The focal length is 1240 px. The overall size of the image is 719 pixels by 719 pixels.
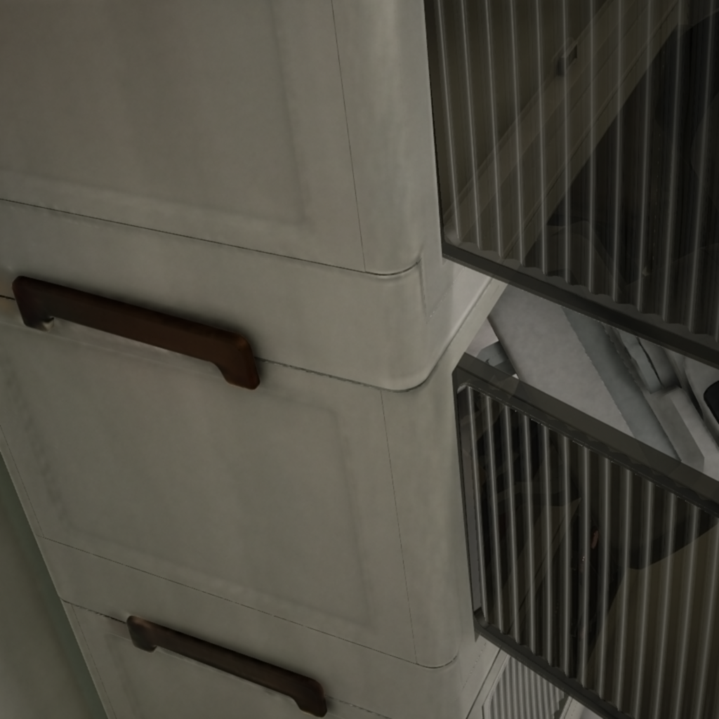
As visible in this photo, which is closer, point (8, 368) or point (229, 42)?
point (229, 42)

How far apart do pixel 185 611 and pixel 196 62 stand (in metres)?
0.389

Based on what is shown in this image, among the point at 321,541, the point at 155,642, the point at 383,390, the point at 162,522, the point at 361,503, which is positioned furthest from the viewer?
the point at 155,642

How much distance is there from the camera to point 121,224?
22.46 inches

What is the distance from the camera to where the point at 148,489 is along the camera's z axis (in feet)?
2.309

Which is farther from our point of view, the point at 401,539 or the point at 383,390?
the point at 401,539

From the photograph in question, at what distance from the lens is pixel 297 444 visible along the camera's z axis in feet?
2.019

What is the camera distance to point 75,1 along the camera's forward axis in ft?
1.650

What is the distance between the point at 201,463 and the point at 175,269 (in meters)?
0.133

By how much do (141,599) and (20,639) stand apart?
0.123 m

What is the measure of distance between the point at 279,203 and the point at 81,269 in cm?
13.4

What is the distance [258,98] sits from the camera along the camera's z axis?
49.1 cm

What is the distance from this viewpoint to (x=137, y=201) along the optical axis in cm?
55.8

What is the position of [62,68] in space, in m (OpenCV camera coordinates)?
(-0.127, -0.124, 0.530)

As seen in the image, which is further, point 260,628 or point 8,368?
point 260,628

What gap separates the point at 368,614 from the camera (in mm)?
679

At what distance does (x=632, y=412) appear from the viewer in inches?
26.44

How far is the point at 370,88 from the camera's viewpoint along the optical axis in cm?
46.2

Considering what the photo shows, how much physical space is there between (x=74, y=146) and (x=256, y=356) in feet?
0.415

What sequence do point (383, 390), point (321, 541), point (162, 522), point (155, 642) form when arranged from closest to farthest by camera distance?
point (383, 390)
point (321, 541)
point (162, 522)
point (155, 642)

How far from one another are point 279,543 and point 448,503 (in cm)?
10.8

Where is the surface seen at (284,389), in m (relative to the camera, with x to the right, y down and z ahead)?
(-0.036, 0.014, 0.590)

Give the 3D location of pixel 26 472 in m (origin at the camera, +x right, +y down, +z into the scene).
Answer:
(-0.202, 0.069, 0.751)
